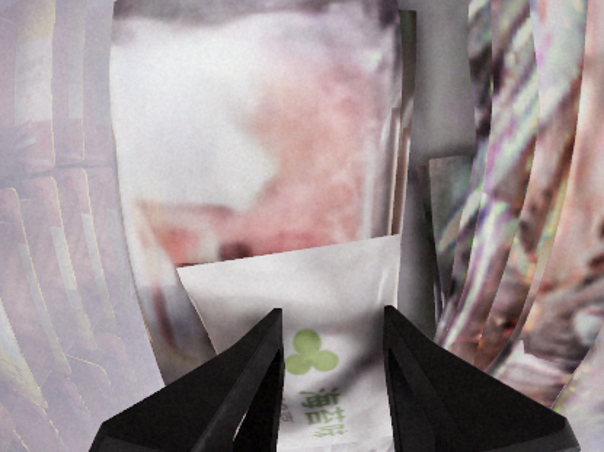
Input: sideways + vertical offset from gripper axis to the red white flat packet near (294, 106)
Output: To line the gripper up with the red white flat packet near (294, 106) in its own frame, it should move 1.2 centimeters to the left and 6.9 centimeters up.
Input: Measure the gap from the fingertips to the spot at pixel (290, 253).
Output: The fingertips are 2.8 centimeters from the spot at pixel (290, 253).
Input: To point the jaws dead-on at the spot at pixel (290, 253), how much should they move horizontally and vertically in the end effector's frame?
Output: To center the spot at pixel (290, 253) on the tool axis, the gripper moves 1.4 centimeters to the left and 2.3 centimeters up.
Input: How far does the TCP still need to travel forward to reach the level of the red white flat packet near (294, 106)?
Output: Roughly 1.8 centimeters ahead of the tips.
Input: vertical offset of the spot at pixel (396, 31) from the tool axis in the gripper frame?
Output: The up/down offset of the spot at pixel (396, 31) from the tool axis, in gripper coordinates, is 9.5 centimeters up.
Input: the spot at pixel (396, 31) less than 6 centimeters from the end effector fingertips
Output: no
